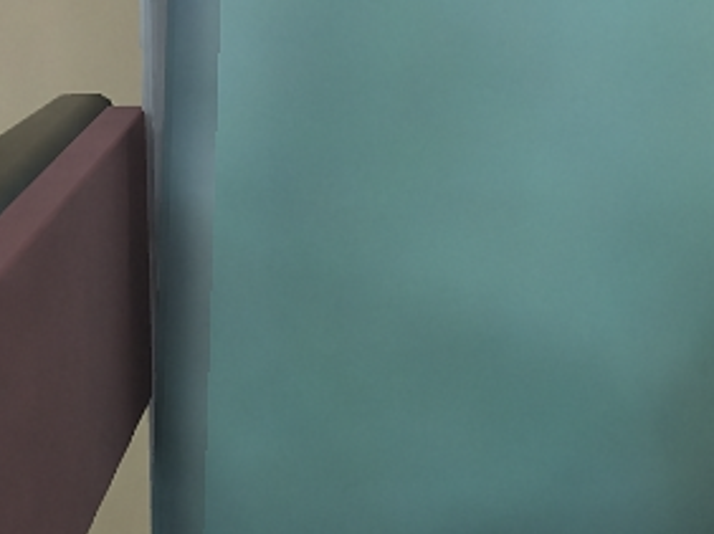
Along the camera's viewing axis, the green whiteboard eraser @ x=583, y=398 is 9.4 cm out.
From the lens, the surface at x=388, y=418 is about 9.5 cm away.
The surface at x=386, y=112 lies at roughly 9.5 cm from the camera.
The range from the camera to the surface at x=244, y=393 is 9.6 cm.
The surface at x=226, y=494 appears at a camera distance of 9.6 cm.
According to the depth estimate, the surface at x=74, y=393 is 8.5 cm from the camera.
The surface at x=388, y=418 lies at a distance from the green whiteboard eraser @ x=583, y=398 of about 1.3 cm.
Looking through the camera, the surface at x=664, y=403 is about 9.4 cm away.
